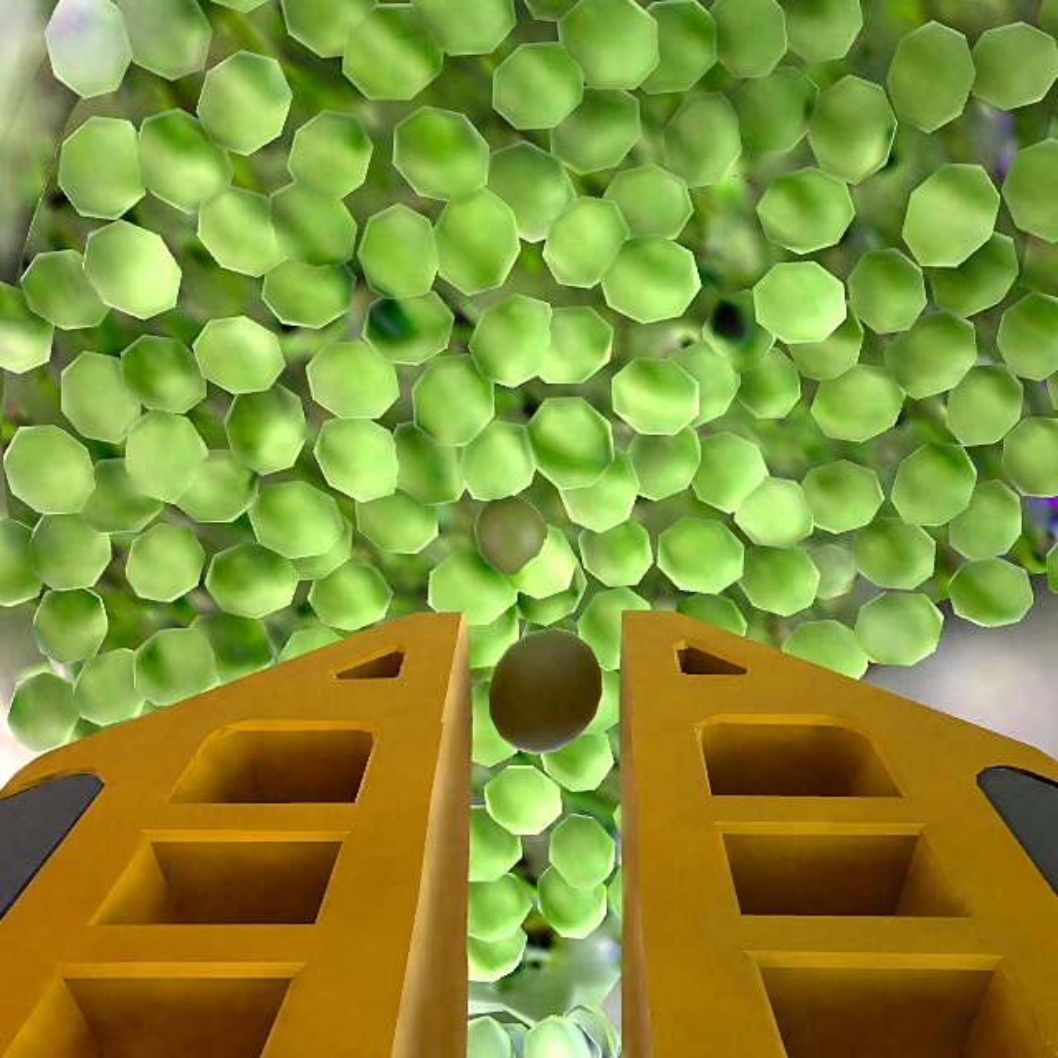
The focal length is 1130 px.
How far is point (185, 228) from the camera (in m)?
0.142
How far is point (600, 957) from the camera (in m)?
0.173
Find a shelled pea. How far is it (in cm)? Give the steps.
Position in the image: (551, 706)
Endpoints: (544, 630), (544, 753)
Size in the image = 753 − 630 = 123 px
Actual size ≈ 1.0 cm
Distance = focal length × actual size / size in the image = 1130 × 1.0 / 123 = 9.2 cm
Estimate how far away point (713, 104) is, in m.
0.135
